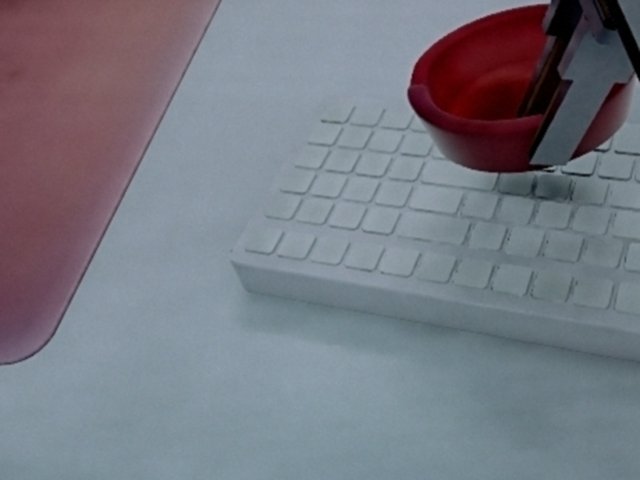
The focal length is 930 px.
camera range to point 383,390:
426 mm
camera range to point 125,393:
458 mm
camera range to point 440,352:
432 mm
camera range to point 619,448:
382 mm
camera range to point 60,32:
672 mm
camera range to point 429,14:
596 mm
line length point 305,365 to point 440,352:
65 mm
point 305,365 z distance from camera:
445 mm
